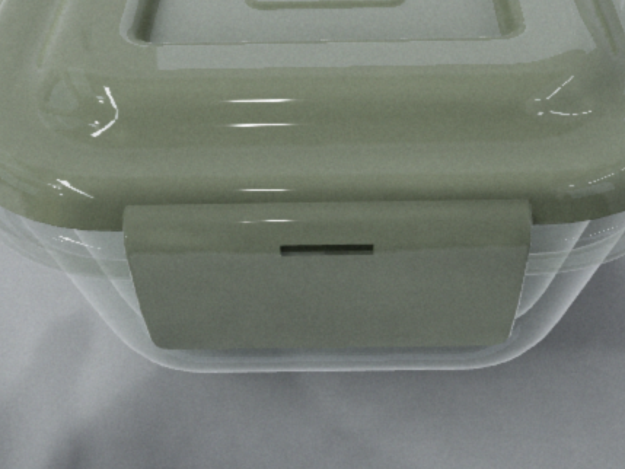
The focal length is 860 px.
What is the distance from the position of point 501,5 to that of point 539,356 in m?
0.06

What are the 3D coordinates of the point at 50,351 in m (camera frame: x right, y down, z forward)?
(-0.046, 0.021, 0.154)

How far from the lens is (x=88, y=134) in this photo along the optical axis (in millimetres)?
105

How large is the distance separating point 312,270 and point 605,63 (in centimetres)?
4.5

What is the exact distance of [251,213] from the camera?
0.327 ft

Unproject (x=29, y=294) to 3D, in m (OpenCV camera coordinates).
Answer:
(-0.053, 0.011, 0.163)

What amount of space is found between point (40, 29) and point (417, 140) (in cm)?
5.7

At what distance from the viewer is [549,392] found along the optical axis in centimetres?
14.4

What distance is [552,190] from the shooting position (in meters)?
0.10

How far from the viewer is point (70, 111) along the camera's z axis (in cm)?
10.6

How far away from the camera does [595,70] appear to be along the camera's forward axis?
0.345 ft

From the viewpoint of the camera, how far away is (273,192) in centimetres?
10.0

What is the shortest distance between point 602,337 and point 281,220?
7.8 centimetres

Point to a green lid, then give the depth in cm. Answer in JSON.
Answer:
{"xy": [324, 60], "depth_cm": 10.6}

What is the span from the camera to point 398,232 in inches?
3.90
